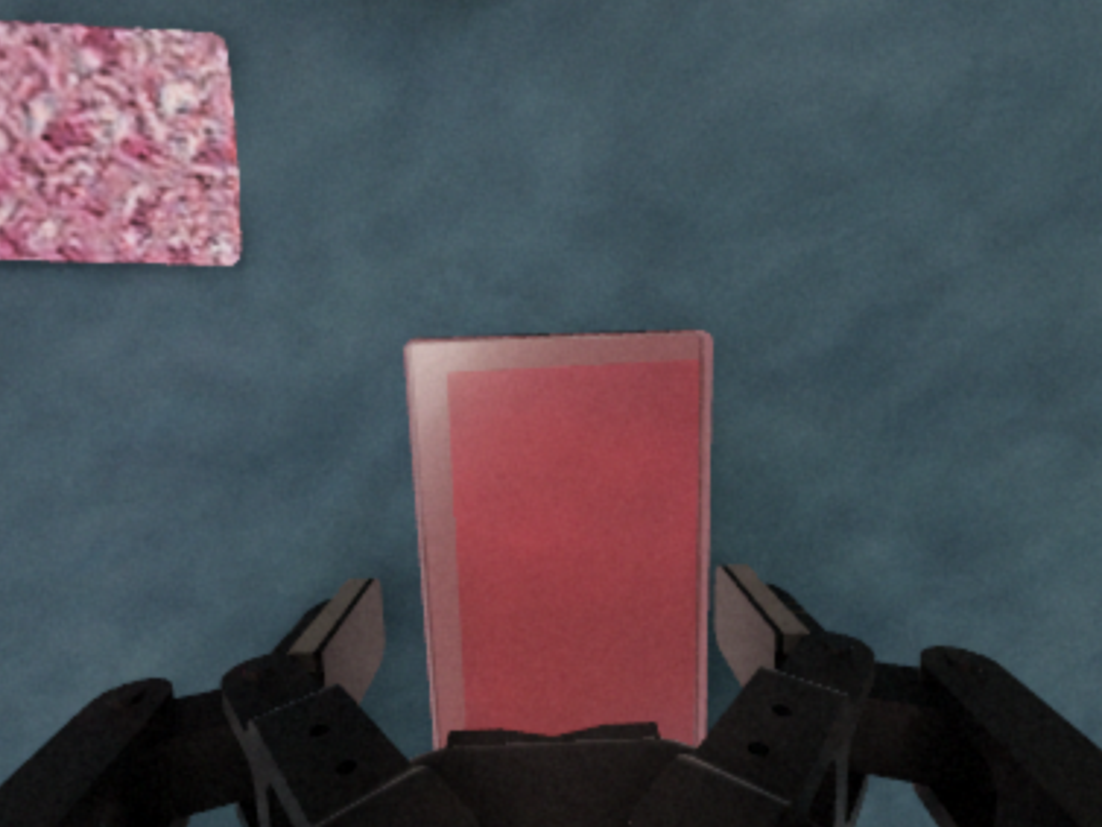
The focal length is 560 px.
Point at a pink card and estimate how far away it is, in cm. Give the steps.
Location: (62, 173)
Edge pixels: (36, 259), (42, 23)
Size in pixels = √((42 - 36)² + (259 - 23)²) = 236 px
Real size ≈ 5.5 cm
Depth = focal length · real size / size in pixels = 560 · 5.5 / 236 = 13.1 cm
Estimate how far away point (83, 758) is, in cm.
7.8
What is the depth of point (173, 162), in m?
0.142
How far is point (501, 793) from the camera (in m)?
0.071
